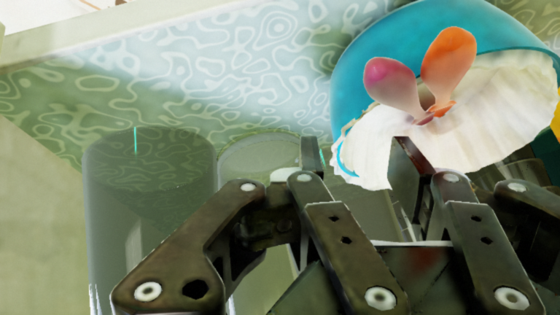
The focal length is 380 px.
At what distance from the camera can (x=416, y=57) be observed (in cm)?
16.7

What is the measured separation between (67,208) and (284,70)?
0.162m

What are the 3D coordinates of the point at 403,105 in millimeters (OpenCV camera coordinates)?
(56, -24, 174)

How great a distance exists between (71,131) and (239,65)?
4.20 inches

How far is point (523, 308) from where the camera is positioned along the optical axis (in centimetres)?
7.2

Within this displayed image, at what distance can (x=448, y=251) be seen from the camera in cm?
9.6

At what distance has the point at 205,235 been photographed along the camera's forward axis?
0.098 m

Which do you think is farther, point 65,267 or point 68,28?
point 65,267

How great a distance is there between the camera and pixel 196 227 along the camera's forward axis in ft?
0.333

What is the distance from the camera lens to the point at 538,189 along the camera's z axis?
0.120 meters

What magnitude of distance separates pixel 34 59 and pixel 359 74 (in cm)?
15.2

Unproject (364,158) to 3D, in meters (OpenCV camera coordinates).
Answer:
(0.055, 0.001, 0.248)

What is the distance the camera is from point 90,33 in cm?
17.7

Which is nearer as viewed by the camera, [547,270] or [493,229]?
[493,229]

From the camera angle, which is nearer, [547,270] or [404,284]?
[404,284]

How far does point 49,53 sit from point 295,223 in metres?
0.140

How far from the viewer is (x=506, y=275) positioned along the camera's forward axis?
0.262 ft
